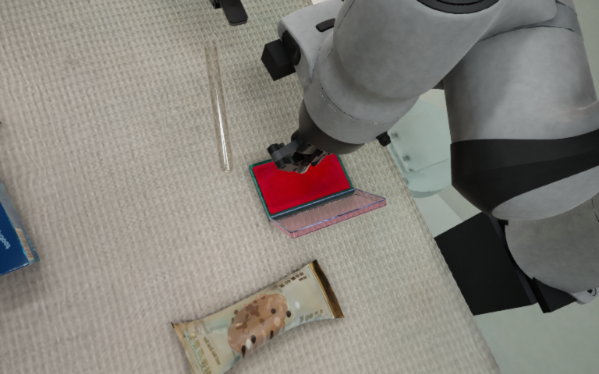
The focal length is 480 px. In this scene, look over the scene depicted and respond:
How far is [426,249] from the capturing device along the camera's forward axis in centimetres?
63.9

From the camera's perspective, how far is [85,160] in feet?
1.931

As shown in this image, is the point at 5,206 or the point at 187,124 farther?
the point at 187,124

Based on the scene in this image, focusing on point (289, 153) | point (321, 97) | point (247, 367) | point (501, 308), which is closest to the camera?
point (321, 97)

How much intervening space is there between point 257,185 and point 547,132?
38.8cm

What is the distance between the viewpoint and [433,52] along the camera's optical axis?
0.283m

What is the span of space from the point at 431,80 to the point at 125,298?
0.414 m

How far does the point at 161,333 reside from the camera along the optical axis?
1.764 feet

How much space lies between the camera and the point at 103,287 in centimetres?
54.3

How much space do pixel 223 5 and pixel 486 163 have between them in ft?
1.209

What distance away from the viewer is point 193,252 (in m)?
0.576

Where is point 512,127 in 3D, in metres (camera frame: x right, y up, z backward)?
(0.131, 0.037, -0.296)

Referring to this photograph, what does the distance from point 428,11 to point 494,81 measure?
0.079 m

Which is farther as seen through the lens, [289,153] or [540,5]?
[289,153]

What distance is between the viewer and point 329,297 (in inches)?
22.74

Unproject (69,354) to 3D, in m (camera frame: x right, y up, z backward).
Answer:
(-0.247, -0.179, -0.513)

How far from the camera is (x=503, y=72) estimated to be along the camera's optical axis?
0.306 meters

